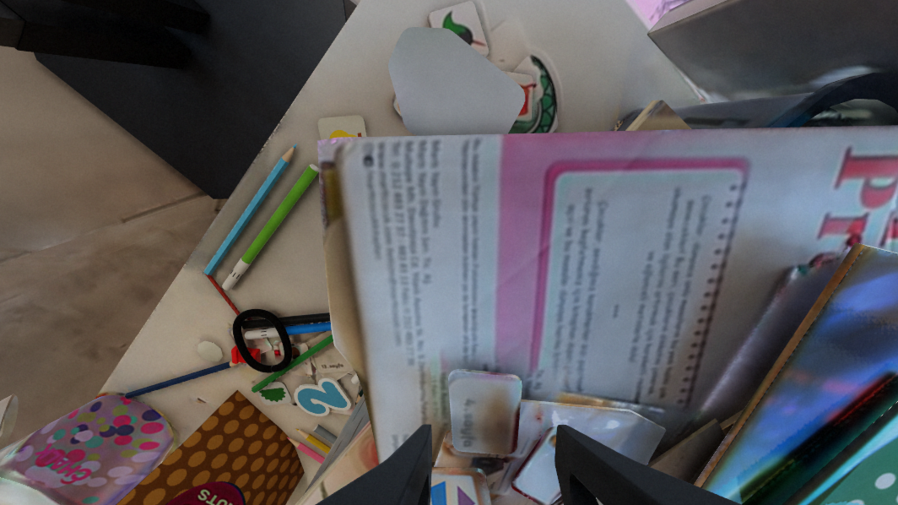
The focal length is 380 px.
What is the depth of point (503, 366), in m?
0.13
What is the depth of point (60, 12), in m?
0.64
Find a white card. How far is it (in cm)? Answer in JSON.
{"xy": [499, 402], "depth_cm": 12.9}
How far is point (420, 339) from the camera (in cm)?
13.0
